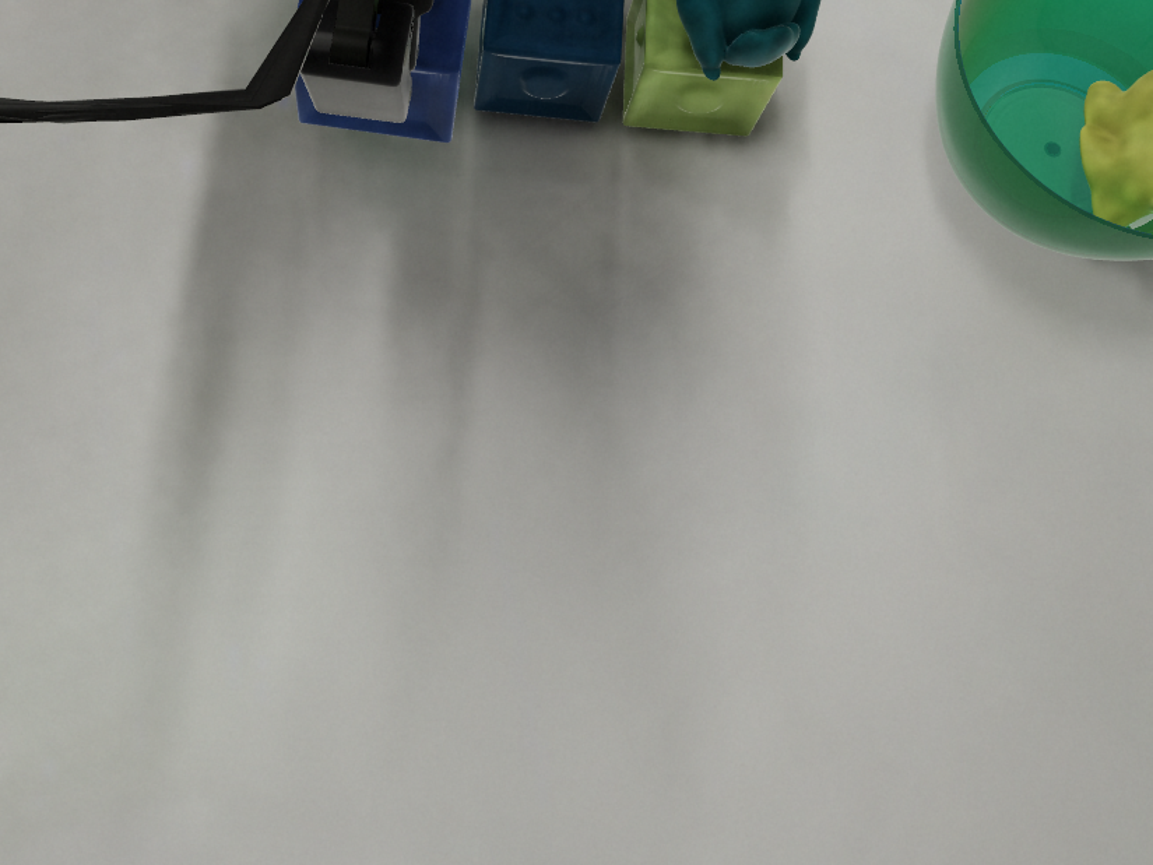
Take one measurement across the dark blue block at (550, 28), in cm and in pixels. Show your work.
Real span ≈ 5.5 cm
Edge pixels: (480, 21), (621, 35)
Span in the image = √((621 - 480)² + (35 - 21)²) = 142 px
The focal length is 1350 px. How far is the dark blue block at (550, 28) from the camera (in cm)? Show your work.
Depth = focal length · real span / span in the image = 1350 · 5.5 / 142 = 52.3 cm
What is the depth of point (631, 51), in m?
0.579
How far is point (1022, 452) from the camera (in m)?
0.532
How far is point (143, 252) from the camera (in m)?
0.547
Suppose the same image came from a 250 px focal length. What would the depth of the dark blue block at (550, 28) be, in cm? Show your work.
Depth = focal length · real span / span in the image = 250 · 5.5 / 142 = 9.7 cm
